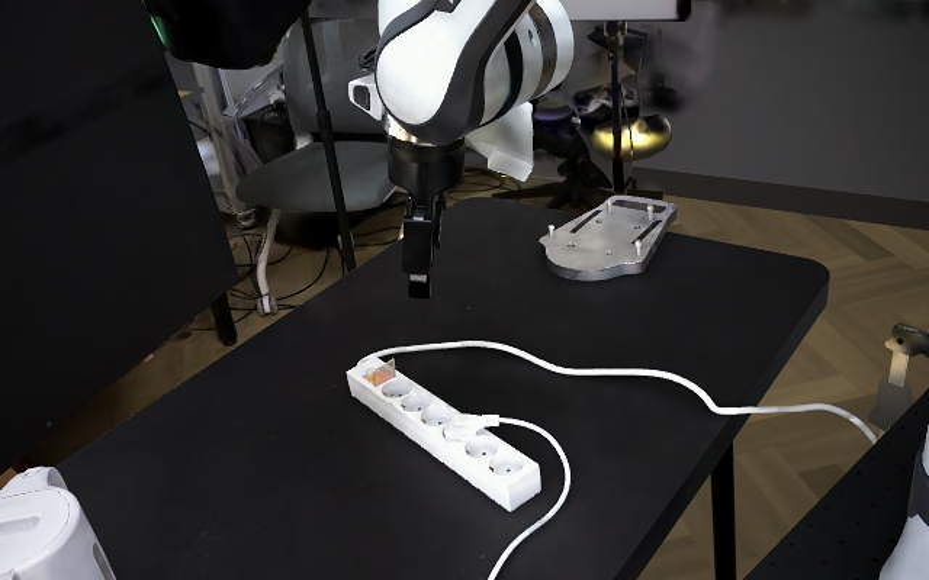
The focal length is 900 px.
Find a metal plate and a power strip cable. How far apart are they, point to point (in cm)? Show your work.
Metal plate: pixel (617, 237), depth ≈ 146.9 cm
Power strip cable: pixel (765, 408), depth ≈ 107.6 cm
Offset in the image plane ≈ 25.4 cm
Depth offset = 146.9 - 107.6 = 39.3 cm
Straight-line distance = sqrt(offset in the image plane^2 + depth offset^2) = sqrt(25.4^2 + 39.3^2) = 46.8 cm
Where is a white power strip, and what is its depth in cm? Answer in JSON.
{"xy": [482, 464], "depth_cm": 99.4}
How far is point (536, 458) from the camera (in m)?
1.052
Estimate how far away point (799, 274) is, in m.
1.341
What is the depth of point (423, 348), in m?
1.280
